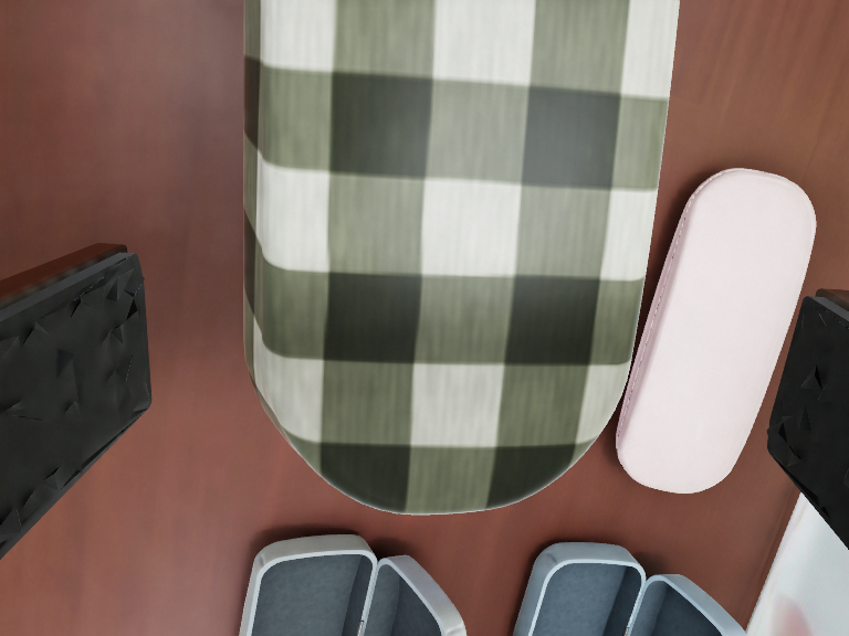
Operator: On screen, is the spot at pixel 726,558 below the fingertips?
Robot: yes
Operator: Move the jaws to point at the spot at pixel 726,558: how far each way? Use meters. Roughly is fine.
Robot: 0.16 right and 0.23 down
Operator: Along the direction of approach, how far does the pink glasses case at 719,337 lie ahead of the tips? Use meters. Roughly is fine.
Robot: 0.21
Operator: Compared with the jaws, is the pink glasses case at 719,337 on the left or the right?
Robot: right
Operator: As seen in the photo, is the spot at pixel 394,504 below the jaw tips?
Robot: yes
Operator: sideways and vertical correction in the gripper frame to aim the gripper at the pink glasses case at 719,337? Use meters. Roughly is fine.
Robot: 0.12 right and 0.08 down
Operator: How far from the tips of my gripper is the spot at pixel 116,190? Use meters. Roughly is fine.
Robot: 0.23
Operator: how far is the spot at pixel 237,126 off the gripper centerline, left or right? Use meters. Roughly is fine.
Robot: 0.09 left
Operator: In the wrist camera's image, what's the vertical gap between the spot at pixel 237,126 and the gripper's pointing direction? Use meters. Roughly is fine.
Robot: 0.02 up
